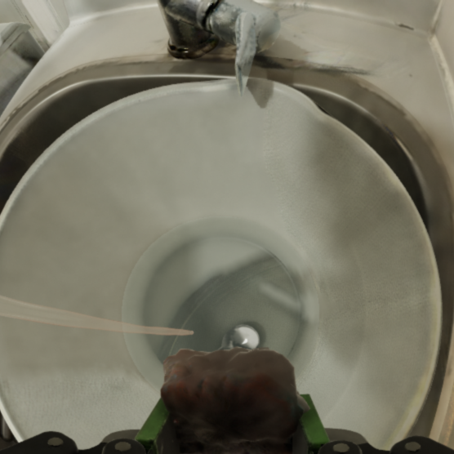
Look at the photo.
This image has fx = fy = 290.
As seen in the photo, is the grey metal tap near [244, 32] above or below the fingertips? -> Above
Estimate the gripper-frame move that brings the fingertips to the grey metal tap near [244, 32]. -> Right by 0.4 centimetres, then up by 19.5 centimetres, then forward by 1.7 centimetres
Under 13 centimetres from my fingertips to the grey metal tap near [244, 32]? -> Nope
